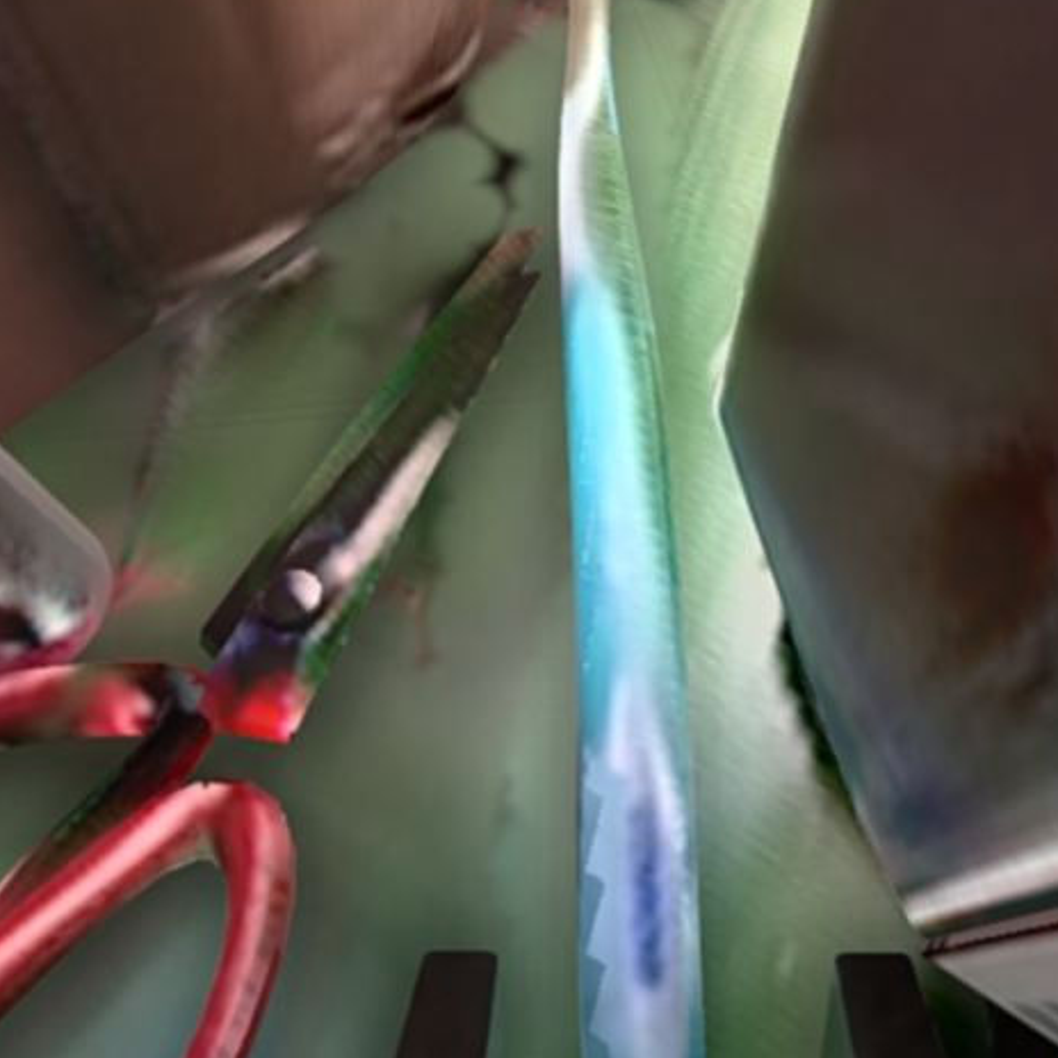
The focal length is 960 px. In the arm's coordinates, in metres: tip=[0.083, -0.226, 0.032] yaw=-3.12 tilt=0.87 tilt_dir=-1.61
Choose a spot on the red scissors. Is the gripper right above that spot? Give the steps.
Red scissors: at (377, 461)
Going straight down, the gripper lands at: (656, 1024)
Gap right in the image ≈ -0.036 m
Gap up in the image ≈ 0.066 m
Image right, in the arm's axes = (cos(yaw), sin(yaw)) = (cos(-3.12), sin(-3.12)) = (-1.000, -0.022)
Image up, in the arm's axes = (-sin(yaw), cos(yaw)) = (0.022, -1.000)
Move = gap right × image right + gap up × image up = -0.036 × (-1.000, -0.022) + 0.066 × (0.022, -1.000) = (0.037, -0.065) m
Target = tip + move = (0.083, -0.226) + (0.037, -0.065) = (0.120, -0.291) m
Distance to move = √(0.037² + (-0.065)²) = 0.075 m
Lined up (within 0.02 m)? 0.075 ≥ 0.02, so no
